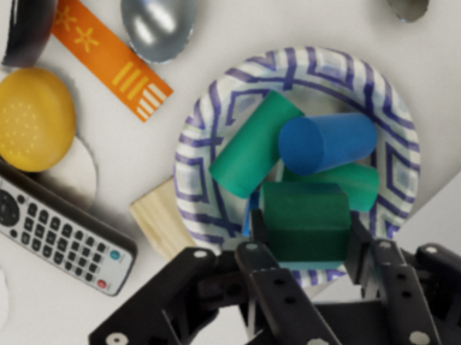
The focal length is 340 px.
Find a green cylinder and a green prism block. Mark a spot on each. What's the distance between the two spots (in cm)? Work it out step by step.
Green cylinder: pixel (256, 150), depth ~ 18.3 cm
Green prism block: pixel (291, 215), depth ~ 14.9 cm
Gap across the image ~ 3.5 cm
Depth gap = 18.3 - 14.9 = 3.4 cm
Straight-line distance = sqrt(gap across the image**2 + depth gap**2) = sqrt(3.5**2 + 3.4**2) = 4.9 cm
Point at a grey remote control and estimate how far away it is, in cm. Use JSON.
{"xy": [61, 224], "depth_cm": 20.4}
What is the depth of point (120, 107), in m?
0.20
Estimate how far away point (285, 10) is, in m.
0.19
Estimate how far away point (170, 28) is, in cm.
18.6
